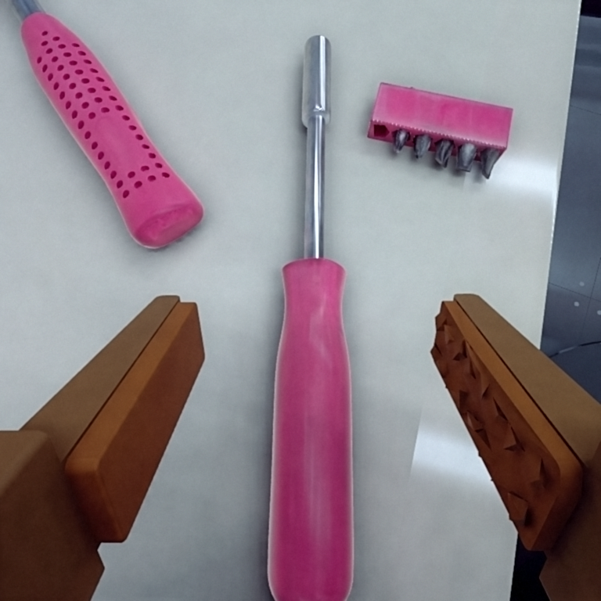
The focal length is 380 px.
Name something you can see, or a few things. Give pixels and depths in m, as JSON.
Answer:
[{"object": "pink screwdriver", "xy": [311, 358], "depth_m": 0.096}, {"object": "pink hammer", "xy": [79, 72], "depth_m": 0.129}]

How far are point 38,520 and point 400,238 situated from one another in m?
0.117

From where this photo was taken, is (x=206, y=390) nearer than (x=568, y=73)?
Yes

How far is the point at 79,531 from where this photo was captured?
0.037 m

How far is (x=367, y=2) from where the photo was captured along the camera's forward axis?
0.152m

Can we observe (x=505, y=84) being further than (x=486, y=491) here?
Yes

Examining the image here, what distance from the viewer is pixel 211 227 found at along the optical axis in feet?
0.426

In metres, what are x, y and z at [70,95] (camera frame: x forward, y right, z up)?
(0.125, -0.076, 0.068)

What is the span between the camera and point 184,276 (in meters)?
0.126

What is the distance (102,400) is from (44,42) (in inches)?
5.95

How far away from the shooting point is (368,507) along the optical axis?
0.353 ft

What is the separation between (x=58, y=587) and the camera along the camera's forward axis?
34mm

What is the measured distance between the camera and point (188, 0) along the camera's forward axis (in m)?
0.155

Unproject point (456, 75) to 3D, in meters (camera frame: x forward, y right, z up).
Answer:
(0.142, 0.059, 0.085)

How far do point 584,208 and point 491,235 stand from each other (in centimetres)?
104.0

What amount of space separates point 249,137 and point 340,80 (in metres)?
0.042

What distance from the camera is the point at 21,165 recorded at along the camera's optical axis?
138mm

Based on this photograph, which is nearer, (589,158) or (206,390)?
(206,390)
